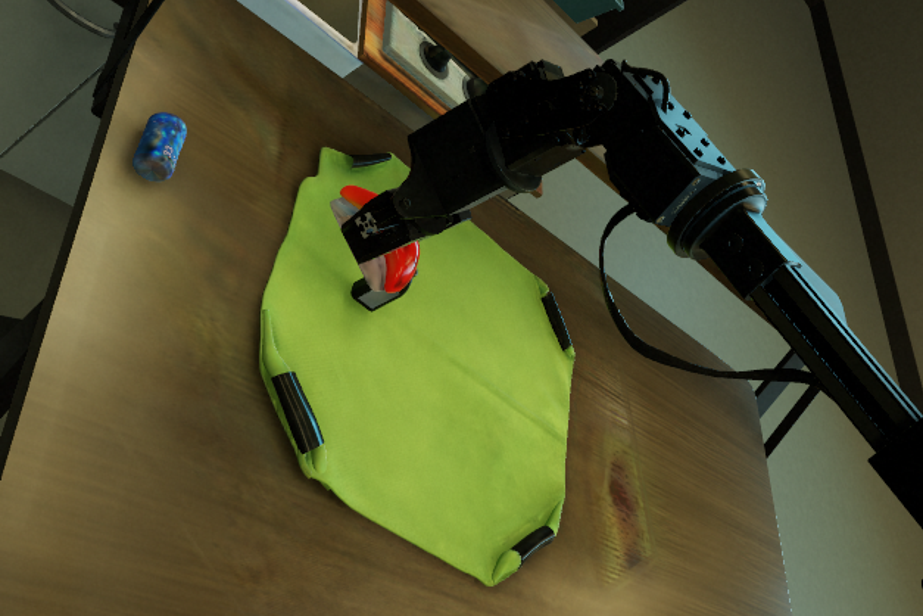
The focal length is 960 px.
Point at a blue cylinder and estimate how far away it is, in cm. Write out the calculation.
Pixel: (153, 161)
Endpoints: (147, 179), (171, 113)
Apparent size = sqrt((171 - 147)**2 + (179 - 113)**2) = 70 px
Real size ~ 4.1 cm
Distance = focal length * real size / apparent size = 960 * 4.1 / 70 = 56.2 cm
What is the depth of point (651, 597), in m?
0.80
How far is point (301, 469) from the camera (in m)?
0.55
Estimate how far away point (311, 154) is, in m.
0.66
